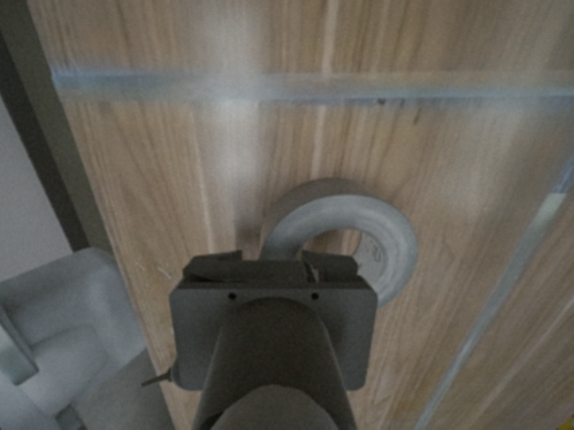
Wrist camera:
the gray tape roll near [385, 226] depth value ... 17.5 cm
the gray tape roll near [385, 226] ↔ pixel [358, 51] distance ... 13.6 cm
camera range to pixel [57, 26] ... 14.1 cm
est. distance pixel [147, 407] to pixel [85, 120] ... 134.4 cm
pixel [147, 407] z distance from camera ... 93.8 cm
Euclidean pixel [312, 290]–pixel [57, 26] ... 25.5 cm
